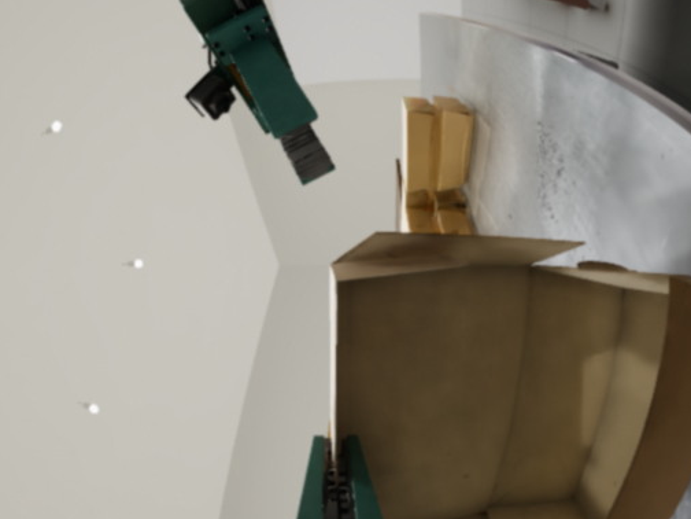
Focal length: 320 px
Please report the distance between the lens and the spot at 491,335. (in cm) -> 12.6
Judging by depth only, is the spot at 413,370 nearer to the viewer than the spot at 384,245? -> no
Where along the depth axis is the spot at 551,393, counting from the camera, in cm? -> 12.3
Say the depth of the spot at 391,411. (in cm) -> 12.0
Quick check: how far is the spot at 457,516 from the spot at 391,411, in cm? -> 9.1
